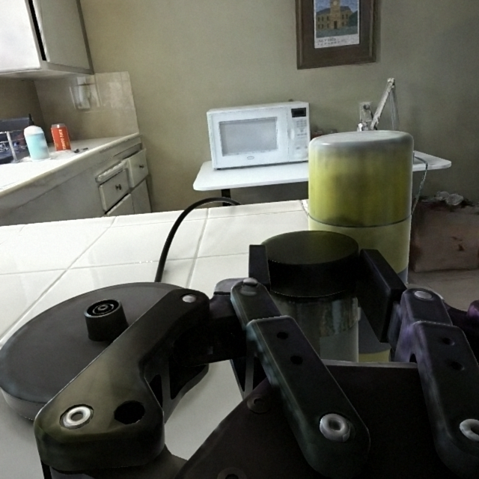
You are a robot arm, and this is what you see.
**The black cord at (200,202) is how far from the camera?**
54.7 centimetres

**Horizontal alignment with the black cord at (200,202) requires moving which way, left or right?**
Left

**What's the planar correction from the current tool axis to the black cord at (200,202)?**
9.2 centimetres left, 8.3 centimetres down

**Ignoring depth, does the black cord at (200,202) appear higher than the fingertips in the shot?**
Yes

